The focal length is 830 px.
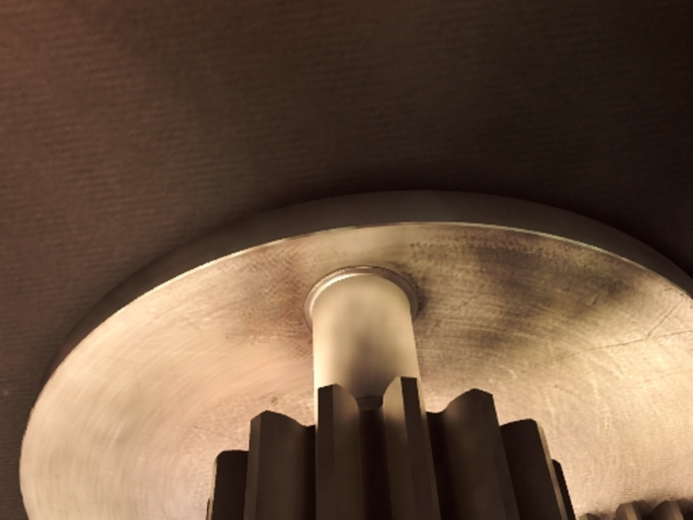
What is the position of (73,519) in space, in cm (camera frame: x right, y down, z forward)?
(-5.1, 4.9, 15.6)

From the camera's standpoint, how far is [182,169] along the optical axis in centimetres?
11.7

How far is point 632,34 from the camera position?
107 mm

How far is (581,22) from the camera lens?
0.106 m

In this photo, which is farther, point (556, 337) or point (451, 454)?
point (556, 337)

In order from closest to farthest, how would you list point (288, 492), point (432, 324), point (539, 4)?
point (288, 492)
point (539, 4)
point (432, 324)

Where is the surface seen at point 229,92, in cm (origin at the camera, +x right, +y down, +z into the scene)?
(-1.5, -2.2, 11.0)

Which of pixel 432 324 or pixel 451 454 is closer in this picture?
pixel 451 454

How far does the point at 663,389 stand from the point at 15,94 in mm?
110

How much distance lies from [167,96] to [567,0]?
53 mm

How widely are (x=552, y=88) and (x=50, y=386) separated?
3.50 inches

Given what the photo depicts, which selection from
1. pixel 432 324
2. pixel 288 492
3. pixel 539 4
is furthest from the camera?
pixel 432 324

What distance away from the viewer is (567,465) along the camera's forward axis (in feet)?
0.499

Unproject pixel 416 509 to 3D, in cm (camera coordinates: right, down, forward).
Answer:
(0.6, 2.2, 7.5)

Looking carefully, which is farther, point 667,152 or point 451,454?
point 667,152

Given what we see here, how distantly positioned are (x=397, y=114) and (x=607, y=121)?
29mm

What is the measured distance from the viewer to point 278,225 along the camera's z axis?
0.119m

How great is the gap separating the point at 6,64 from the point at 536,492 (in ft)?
0.269

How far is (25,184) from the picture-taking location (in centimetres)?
11.8

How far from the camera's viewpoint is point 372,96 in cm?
11.1

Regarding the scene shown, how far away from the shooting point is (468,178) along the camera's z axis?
0.120 metres

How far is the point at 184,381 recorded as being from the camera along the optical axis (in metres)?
0.133

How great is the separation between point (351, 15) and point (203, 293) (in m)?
0.045
